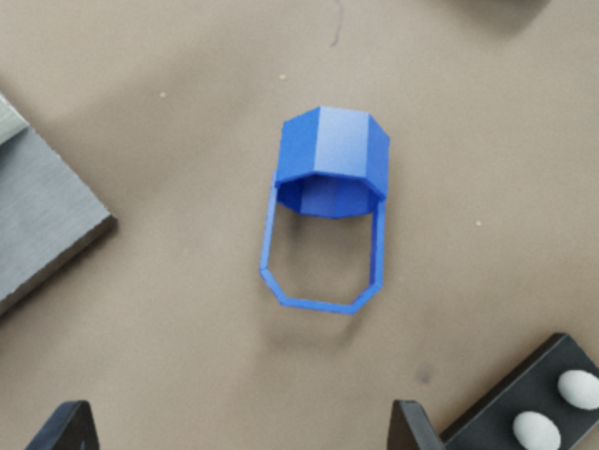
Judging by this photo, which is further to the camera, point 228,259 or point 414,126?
point 414,126

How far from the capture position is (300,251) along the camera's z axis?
0.697 feet

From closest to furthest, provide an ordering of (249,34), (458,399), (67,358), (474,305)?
1. (67,358)
2. (458,399)
3. (474,305)
4. (249,34)

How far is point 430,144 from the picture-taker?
0.827 ft

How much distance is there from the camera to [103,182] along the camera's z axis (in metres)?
0.209

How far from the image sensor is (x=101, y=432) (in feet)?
0.537

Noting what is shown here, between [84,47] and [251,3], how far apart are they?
136mm

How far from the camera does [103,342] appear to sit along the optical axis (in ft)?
0.584

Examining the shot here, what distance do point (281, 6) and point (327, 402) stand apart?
300mm

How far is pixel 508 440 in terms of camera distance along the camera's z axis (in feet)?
0.601

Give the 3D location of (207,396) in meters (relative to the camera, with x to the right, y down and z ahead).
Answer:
(-0.054, 0.099, 0.177)

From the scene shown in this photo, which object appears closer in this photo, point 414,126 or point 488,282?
point 488,282

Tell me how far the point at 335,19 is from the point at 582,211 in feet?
0.779

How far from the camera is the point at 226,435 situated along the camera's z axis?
0.566 feet

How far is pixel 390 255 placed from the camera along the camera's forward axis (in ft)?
0.721

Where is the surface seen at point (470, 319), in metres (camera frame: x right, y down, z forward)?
(0.107, 0.061, 0.213)

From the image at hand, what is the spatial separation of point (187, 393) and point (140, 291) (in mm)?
67

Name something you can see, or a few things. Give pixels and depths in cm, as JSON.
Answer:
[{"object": "blue octagonal container", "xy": [342, 157], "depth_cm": 16.6}]
